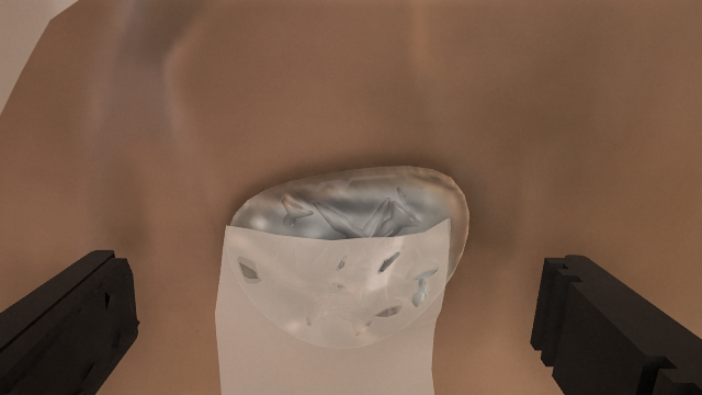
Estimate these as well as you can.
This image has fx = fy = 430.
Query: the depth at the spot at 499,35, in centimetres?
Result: ~7.6cm.
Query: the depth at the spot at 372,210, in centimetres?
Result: ~7.5cm.
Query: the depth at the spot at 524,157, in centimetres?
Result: ~8.2cm.
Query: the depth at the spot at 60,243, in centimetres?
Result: ~8.6cm.
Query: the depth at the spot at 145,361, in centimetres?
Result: ~9.4cm.
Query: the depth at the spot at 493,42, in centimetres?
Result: ~7.6cm.
